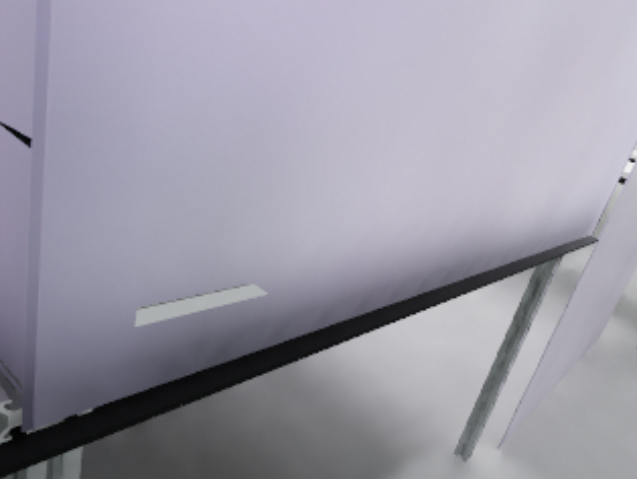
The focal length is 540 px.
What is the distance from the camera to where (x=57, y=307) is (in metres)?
0.30

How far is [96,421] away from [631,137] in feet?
3.69

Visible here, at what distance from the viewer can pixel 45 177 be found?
268 millimetres

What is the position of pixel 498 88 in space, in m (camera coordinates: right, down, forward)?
(0.192, -0.158, 0.568)

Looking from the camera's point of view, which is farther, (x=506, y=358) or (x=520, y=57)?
(x=506, y=358)

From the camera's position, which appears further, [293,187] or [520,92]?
[520,92]

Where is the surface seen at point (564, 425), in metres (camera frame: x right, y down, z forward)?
(0.808, 0.608, 1.670)

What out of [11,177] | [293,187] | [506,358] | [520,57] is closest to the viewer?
[11,177]

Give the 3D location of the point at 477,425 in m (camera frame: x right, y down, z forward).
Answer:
(0.423, 0.491, 1.361)

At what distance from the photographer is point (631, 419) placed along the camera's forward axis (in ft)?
5.91

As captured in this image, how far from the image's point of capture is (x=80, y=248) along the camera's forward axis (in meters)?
0.30

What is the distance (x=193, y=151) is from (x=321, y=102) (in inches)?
4.19

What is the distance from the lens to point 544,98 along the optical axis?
0.67 m

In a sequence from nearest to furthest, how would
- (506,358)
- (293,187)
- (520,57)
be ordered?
(293,187)
(520,57)
(506,358)

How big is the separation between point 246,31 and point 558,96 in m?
0.53

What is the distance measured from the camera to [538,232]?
89.5 centimetres

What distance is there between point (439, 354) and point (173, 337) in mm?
1669

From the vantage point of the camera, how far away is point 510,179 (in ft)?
2.30

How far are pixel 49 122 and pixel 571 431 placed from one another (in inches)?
71.03

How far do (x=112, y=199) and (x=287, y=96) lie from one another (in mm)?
131

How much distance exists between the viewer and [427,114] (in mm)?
490

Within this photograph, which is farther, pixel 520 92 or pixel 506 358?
pixel 506 358

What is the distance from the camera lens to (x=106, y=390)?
352mm
